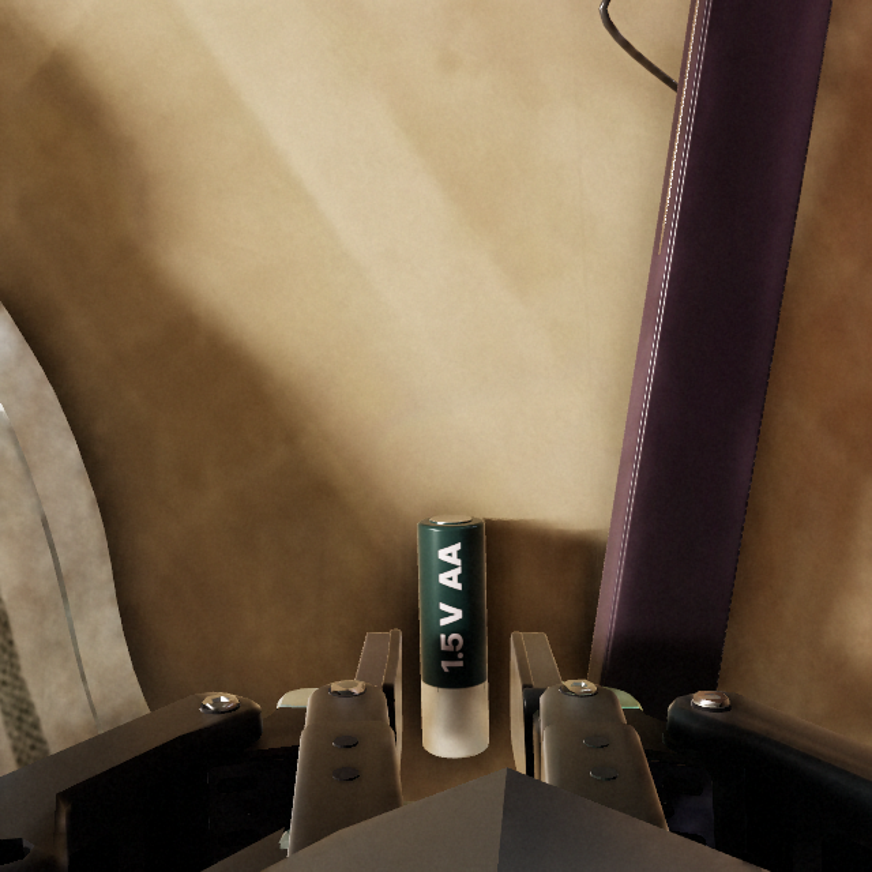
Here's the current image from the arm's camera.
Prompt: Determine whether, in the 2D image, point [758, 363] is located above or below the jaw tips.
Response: above

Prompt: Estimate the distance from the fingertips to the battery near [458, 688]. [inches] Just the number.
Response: 0.3

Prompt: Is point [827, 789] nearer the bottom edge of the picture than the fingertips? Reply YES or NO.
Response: YES

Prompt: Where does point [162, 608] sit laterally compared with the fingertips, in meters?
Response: left 0.061

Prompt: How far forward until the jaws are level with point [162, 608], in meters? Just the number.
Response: 0.009

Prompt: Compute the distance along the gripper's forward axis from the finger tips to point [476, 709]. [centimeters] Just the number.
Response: 0.8

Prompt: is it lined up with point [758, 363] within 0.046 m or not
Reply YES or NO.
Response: NO

